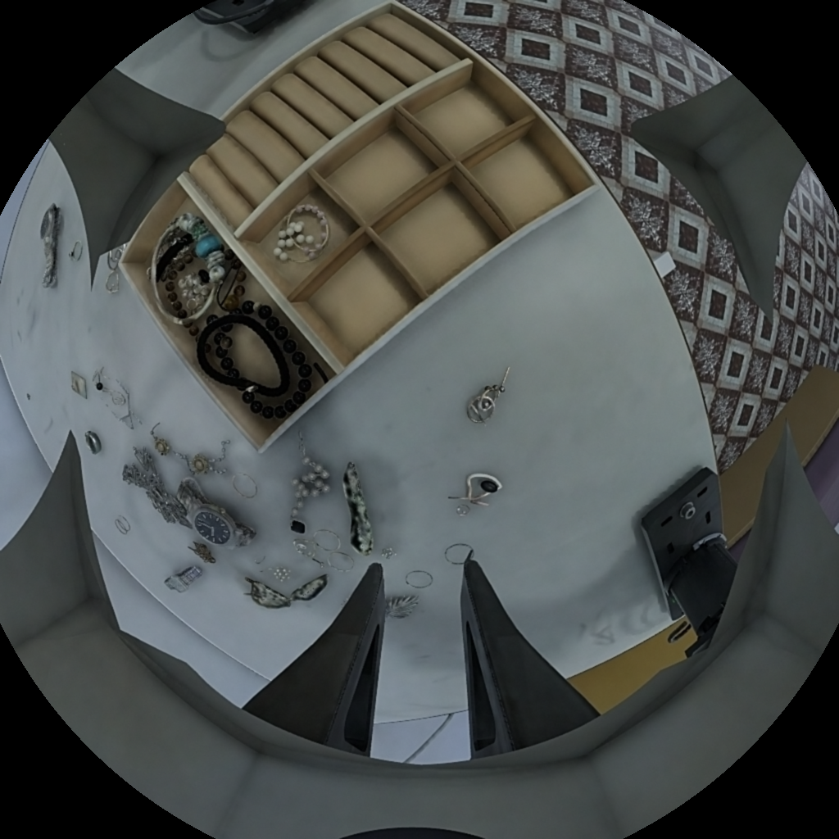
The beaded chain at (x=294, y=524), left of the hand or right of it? Left.
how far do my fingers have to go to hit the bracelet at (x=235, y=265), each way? Left: 9.7 centimetres / up: 10.0 centimetres / forward: 8.4 centimetres.
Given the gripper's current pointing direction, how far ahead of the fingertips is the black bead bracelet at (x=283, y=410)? 7.8 centimetres.
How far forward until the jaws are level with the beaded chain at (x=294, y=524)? 7.7 centimetres.
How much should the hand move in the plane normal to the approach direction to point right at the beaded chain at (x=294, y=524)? Left: 8.8 centimetres / down: 6.3 centimetres.
